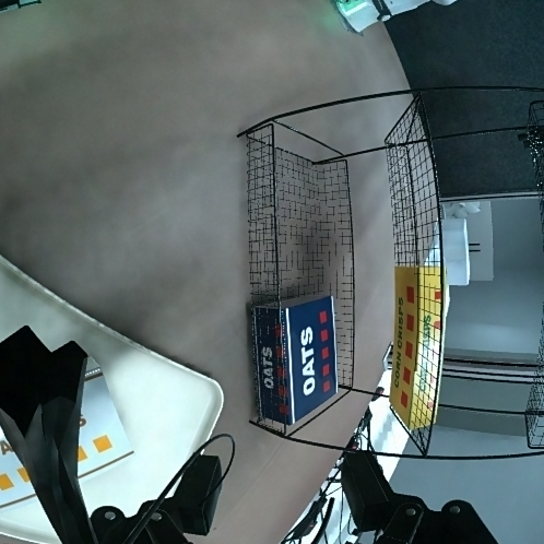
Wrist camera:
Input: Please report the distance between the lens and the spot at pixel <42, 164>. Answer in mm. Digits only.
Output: 184
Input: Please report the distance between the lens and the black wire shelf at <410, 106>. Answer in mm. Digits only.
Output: 255
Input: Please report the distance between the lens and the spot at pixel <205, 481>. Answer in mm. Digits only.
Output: 110
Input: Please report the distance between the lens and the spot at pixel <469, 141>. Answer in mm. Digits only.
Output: 1205
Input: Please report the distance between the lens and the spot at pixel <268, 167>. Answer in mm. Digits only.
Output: 396
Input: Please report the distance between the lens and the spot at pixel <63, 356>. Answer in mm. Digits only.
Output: 14
